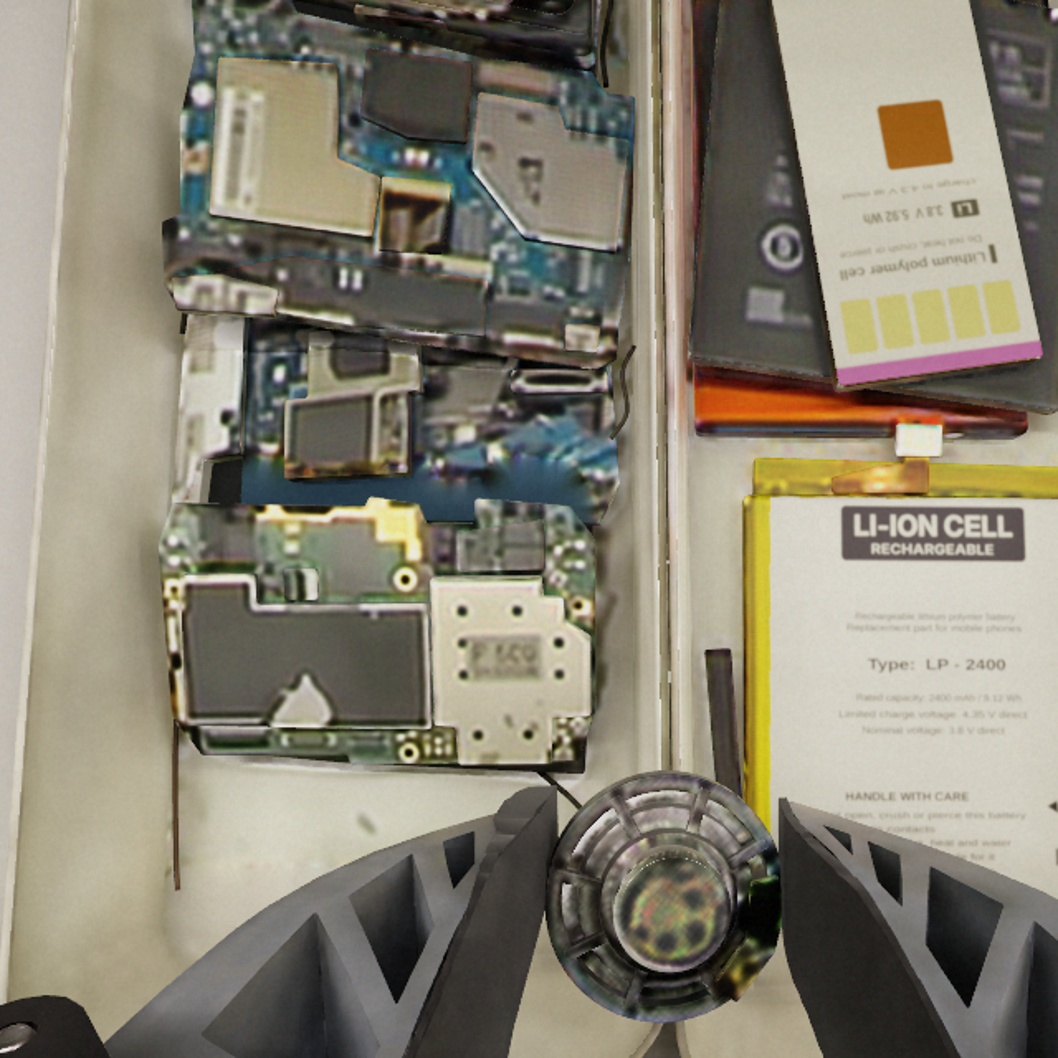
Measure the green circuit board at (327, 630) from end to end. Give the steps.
True span ≈ 6.8 cm
Endpoints: (165, 630), (595, 630)
Span in the image = 595 - 165 = 430 px
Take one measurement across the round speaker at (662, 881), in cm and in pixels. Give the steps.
True span ≈ 2.9 cm
Endpoints: (662, 770), (662, 1023)
Span in the image = 1023 - 770 = 253 px
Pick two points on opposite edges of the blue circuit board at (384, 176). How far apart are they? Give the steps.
True span ≈ 7.2 cm
Endpoints: (180, 149), (633, 211)
Span in the image = √((633 - 180)² + (211 - 149)²) = 457 px
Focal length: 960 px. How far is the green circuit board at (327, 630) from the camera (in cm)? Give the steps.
Distance = focal length · true span / span in the image = 960 · 6.8 / 430 = 15.2 cm
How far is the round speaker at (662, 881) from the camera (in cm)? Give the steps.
Distance = focal length · true span / span in the image = 960 · 2.9 / 253 = 11.0 cm
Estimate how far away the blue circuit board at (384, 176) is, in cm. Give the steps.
Distance = focal length · true span / span in the image = 960 · 7.2 / 457 = 15.1 cm
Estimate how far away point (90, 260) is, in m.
0.145
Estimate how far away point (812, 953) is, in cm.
9.9
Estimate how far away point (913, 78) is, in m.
0.166
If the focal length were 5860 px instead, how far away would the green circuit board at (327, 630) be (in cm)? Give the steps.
Distance = focal length · true span / span in the image = 5860 · 6.8 / 430 = 92.7 cm
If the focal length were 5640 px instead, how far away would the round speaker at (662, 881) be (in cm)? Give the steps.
Distance = focal length · true span / span in the image = 5640 · 2.9 / 253 = 64.6 cm
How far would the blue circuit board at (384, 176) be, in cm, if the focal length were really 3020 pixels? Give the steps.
Distance = focal length · true span / span in the image = 3020 · 7.2 / 457 = 47.6 cm
